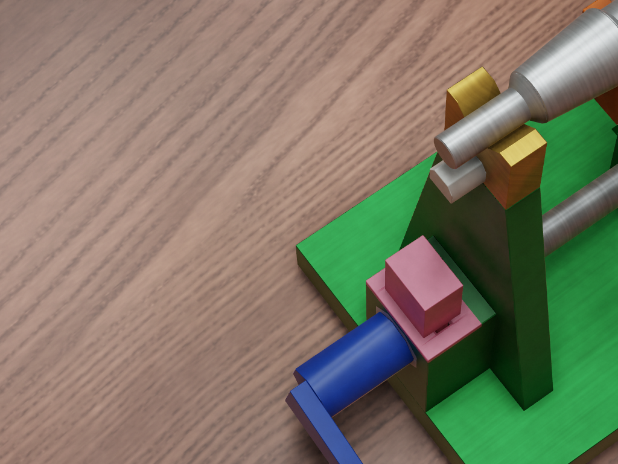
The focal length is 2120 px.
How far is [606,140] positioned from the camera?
712 mm

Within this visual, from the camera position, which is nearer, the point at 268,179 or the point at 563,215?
the point at 563,215

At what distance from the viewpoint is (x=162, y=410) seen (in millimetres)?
700

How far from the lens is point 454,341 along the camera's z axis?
634 millimetres

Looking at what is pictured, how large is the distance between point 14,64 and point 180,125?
65 millimetres

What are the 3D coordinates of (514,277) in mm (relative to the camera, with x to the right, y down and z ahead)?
(58, 13, 604)

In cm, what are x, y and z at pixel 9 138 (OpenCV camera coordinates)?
(-10.5, -3.3, 74.1)

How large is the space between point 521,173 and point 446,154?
21 mm

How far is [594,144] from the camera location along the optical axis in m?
0.71

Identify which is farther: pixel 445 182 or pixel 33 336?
pixel 33 336

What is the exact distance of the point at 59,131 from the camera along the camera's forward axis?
29.21 inches

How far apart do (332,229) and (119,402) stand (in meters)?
0.09

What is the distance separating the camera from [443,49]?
75.0cm

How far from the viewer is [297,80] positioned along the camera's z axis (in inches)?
29.41

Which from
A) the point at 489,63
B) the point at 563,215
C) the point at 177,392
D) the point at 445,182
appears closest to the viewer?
the point at 445,182

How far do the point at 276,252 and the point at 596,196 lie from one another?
11.8 cm

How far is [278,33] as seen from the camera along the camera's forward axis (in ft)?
2.48
